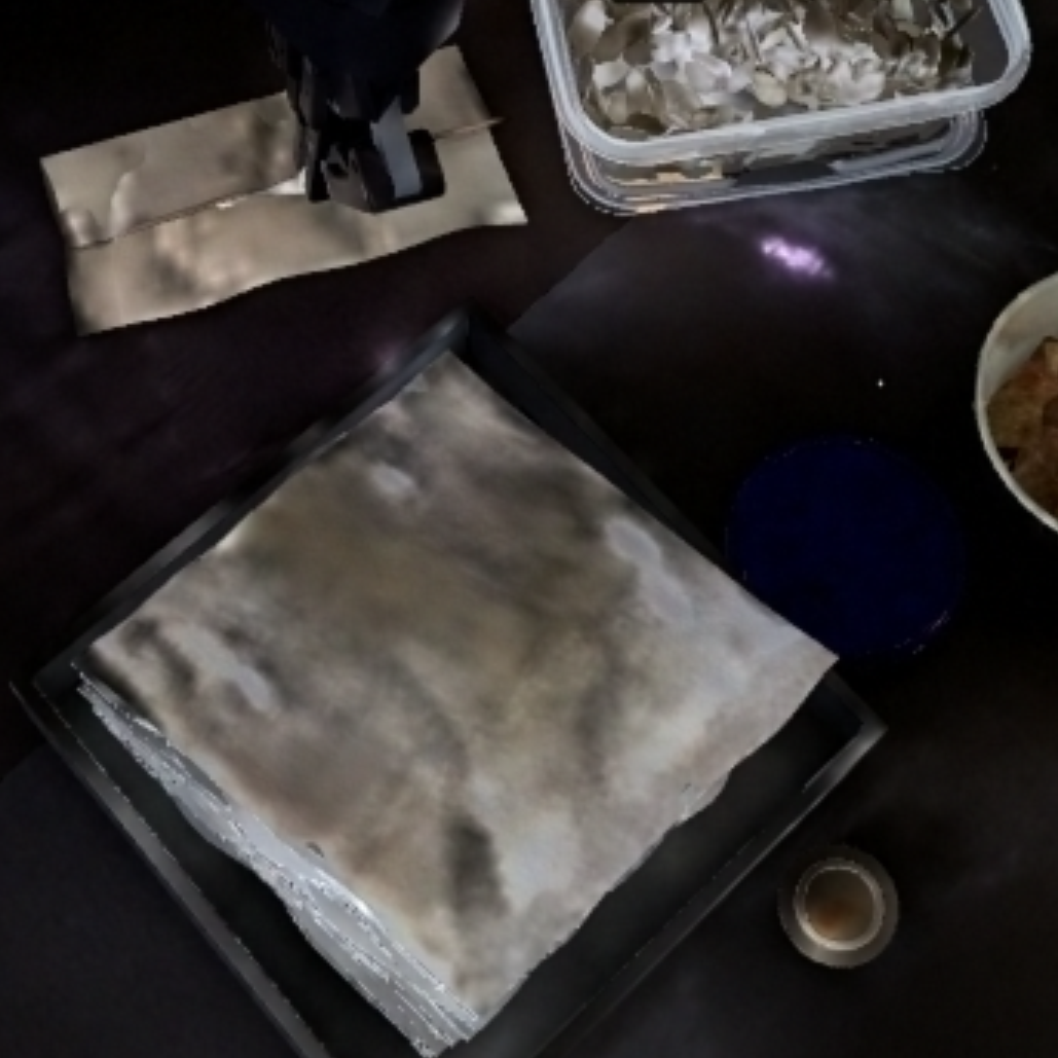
Operator: how wide would u say the napkin located at (x=485, y=714) is
In centimeters, please.
Robot: 16.9
Operator: Please tell me the depth of the napkin located at (x=485, y=714) as seen from the camera. In centimeters, please.
Robot: 69.8
